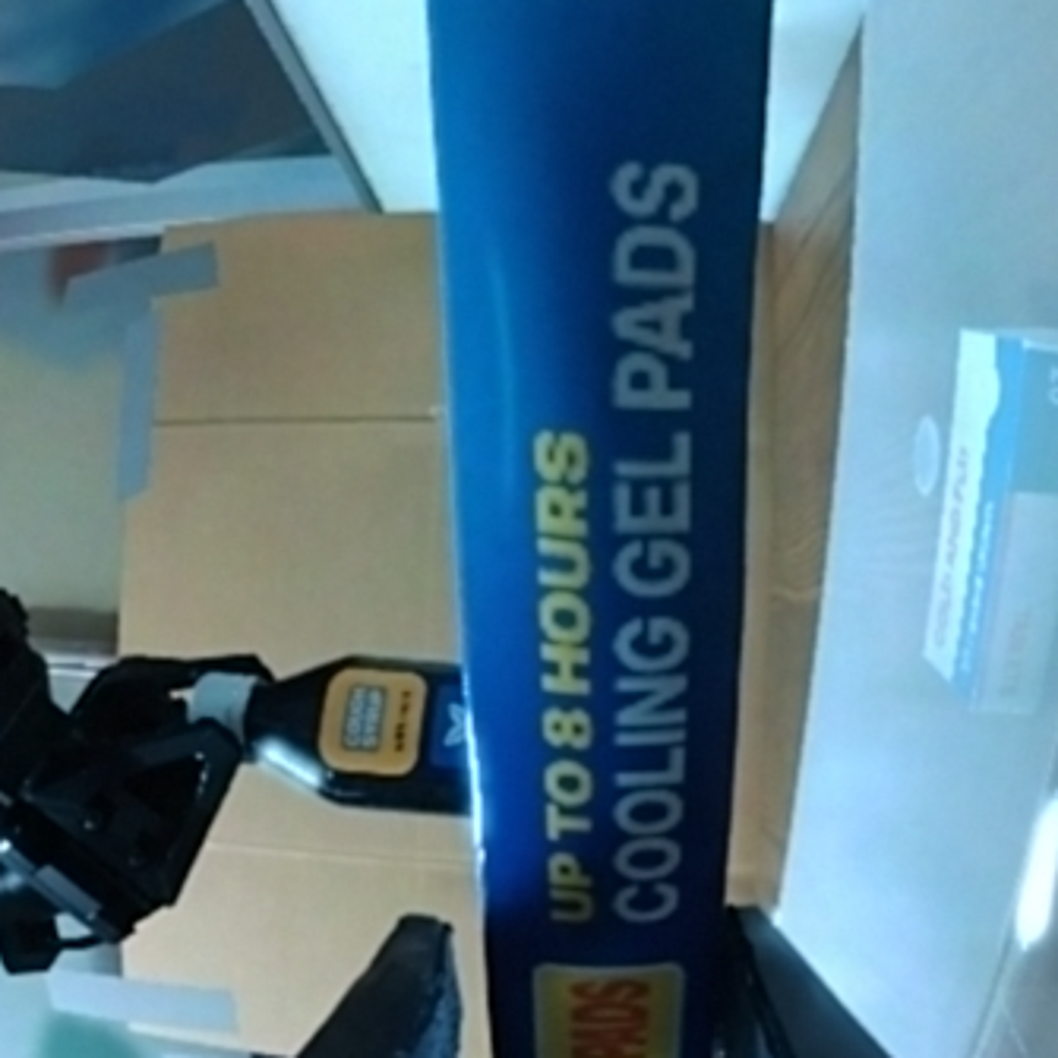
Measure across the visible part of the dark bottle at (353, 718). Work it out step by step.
Actual size ≈ 5.0 cm
Opposite edges: (347, 808), (359, 653)
Size in pixels = √((359 - 347)² + (808 - 653)²) = 155 px
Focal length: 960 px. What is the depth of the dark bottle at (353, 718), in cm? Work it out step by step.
Depth = focal length × actual size / size in pixels = 960 × 5.0 / 155 = 31.0 cm
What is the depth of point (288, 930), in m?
0.81
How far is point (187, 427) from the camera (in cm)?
82.7
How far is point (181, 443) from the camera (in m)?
0.83
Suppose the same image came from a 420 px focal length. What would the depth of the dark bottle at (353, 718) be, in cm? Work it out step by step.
Depth = focal length × actual size / size in pixels = 420 × 5.0 / 155 = 13.5 cm
